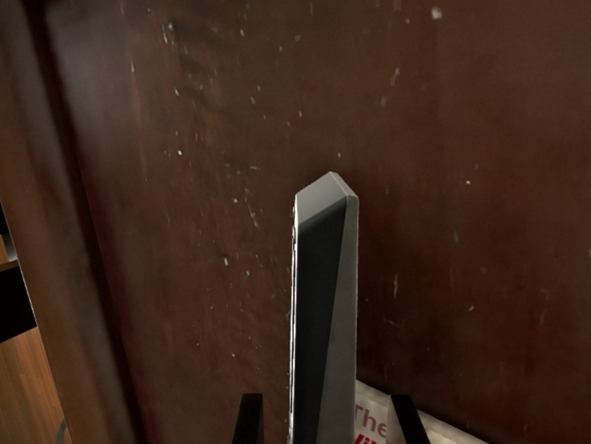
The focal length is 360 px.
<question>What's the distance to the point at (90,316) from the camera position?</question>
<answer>202mm</answer>
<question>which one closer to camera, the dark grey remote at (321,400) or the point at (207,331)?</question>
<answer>the dark grey remote at (321,400)</answer>
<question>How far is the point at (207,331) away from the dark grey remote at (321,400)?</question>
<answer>99mm</answer>
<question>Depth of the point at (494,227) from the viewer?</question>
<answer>114mm</answer>
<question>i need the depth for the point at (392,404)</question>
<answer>116mm</answer>
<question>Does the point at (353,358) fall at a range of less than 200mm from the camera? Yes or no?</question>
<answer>yes</answer>
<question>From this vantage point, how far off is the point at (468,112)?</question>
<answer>110mm</answer>
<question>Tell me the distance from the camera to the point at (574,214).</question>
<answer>104mm</answer>
